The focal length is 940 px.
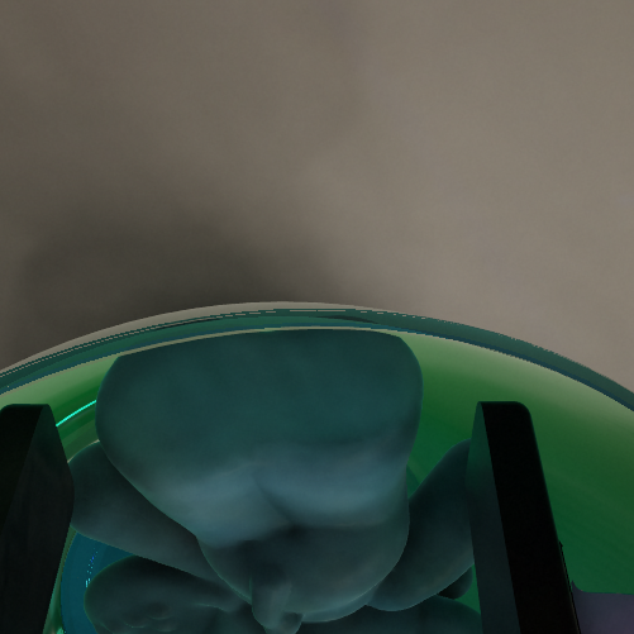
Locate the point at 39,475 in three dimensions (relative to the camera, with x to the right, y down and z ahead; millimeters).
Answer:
(-35, 20, 119)

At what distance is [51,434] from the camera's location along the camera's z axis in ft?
0.408

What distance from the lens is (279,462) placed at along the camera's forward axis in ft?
0.394

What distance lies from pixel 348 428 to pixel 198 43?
0.080 metres

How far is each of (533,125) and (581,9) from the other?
2.3cm

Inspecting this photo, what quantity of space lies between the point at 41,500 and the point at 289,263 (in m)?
0.072

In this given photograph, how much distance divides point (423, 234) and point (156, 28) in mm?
61

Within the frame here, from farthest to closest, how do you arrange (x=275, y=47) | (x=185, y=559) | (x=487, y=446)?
(x=275, y=47) > (x=185, y=559) > (x=487, y=446)

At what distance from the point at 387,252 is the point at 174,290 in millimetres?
41

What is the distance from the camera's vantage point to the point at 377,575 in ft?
0.450

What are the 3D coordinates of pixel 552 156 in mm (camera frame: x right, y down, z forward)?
(46, -31, 181)

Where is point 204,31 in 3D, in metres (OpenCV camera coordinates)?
(-0.020, -0.050, 0.164)

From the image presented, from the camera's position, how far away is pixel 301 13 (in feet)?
0.545

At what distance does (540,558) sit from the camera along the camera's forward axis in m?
0.102

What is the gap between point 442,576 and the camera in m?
0.145

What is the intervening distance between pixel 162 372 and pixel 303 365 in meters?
0.019

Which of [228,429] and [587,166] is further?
[587,166]

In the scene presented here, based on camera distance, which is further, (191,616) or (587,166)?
(587,166)

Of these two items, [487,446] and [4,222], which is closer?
[487,446]

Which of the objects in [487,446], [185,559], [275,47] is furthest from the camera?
[275,47]

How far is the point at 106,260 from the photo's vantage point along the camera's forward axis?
17.0 cm

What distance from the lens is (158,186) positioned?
169mm

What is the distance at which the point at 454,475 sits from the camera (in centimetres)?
14.3
